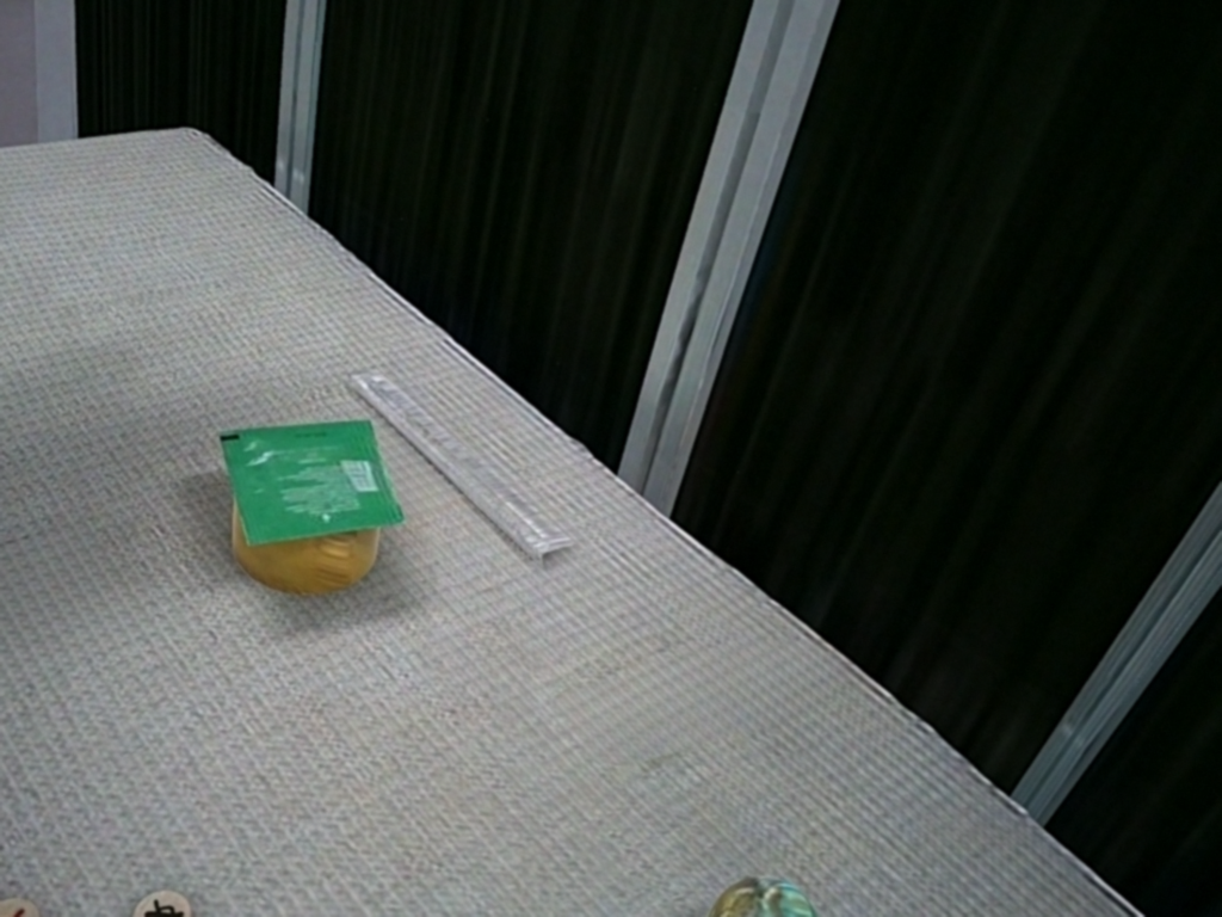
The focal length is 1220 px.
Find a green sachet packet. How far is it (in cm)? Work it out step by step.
Position in the image: (343, 459)
Edges: (232, 488), (385, 467)
Size in the image = sqrt((385 - 232)^2 + (488 - 467)^2) = 154 px
True size ≈ 9.2 cm
Depth = focal length * true size / size in the image = 1220 * 9.2 / 154 = 72.9 cm
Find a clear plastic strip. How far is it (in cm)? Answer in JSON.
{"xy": [481, 492], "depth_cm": 81.8}
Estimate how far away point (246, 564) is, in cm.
72.6
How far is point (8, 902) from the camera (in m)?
0.535
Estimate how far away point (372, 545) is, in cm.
74.3
